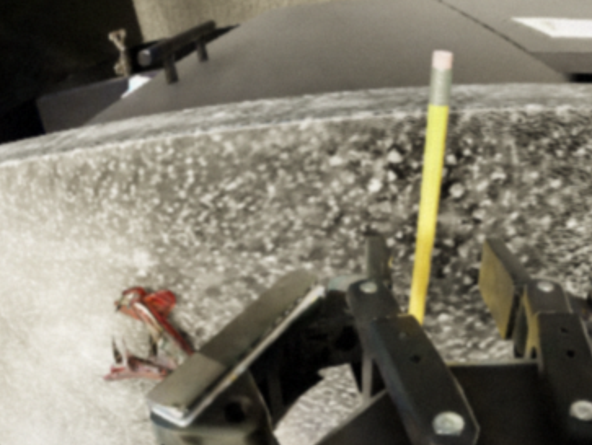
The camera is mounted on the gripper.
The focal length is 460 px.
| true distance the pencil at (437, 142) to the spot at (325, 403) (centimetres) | 18 |
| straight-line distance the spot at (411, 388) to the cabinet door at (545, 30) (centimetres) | 43 |
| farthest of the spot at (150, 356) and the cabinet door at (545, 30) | cabinet door at (545, 30) |
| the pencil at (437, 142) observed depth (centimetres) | 16 |
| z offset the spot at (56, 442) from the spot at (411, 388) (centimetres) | 28 |
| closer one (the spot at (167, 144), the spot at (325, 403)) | spot at (167, 144) |
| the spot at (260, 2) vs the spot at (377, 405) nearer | spot at (377, 405) |
